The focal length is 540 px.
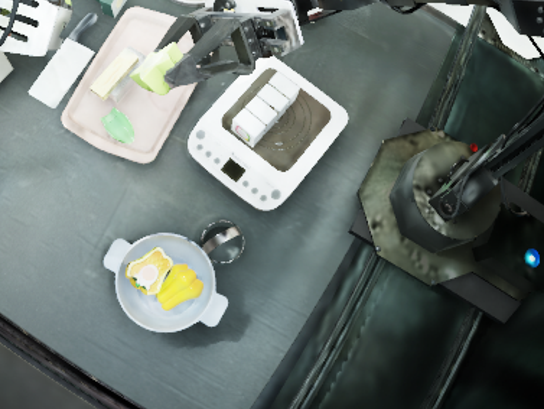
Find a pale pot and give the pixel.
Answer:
(195, 311)

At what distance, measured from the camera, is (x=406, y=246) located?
0.698m

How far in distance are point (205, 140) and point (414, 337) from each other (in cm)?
38.4

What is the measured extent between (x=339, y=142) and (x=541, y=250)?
31.9 centimetres

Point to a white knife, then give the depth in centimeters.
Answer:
(56,87), 71.6 centimeters

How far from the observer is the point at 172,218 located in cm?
70.0

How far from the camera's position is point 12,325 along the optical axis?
2.046 feet

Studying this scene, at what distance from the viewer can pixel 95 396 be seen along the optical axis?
2.032 feet

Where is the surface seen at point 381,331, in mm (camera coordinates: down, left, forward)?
(167, -148, 703)

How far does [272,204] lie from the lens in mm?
692

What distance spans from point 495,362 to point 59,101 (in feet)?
2.230

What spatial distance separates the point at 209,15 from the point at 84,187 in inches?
12.19

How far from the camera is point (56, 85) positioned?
2.351 feet

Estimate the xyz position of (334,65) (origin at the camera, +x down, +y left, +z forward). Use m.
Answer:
(-0.201, -0.094, 0.779)

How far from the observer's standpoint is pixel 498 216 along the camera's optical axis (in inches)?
26.63

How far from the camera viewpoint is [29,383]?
1.699 ft

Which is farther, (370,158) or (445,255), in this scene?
(370,158)
